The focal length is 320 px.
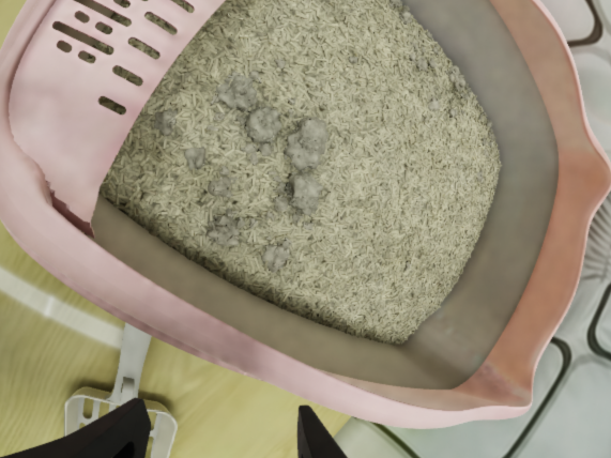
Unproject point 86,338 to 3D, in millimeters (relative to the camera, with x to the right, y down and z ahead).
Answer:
(-176, 96, 207)

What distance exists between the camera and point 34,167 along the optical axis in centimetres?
8.2

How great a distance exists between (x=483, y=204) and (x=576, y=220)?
0.121 metres

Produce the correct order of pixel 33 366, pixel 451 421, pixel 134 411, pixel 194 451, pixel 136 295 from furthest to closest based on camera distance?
pixel 194 451
pixel 33 366
pixel 451 421
pixel 136 295
pixel 134 411

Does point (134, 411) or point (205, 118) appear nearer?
point (134, 411)

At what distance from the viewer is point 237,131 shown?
201 mm

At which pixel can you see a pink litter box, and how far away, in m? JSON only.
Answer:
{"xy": [440, 368], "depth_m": 0.287}

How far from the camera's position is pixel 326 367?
18.3 cm

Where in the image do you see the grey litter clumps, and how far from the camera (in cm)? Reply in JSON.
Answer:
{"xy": [310, 147], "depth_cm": 21.2}

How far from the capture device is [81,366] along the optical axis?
8.22 inches

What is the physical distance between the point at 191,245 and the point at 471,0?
29.5 cm

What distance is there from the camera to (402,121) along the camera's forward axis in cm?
26.4

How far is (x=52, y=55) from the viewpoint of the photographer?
8.4 centimetres

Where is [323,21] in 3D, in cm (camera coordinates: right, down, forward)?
(1.8, -15.9, 21.0)

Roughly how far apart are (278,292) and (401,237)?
12.9cm

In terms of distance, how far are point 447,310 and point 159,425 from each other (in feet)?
1.077

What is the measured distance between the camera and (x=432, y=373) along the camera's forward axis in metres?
0.279

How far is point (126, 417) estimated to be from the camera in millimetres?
69

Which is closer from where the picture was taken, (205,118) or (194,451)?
(205,118)
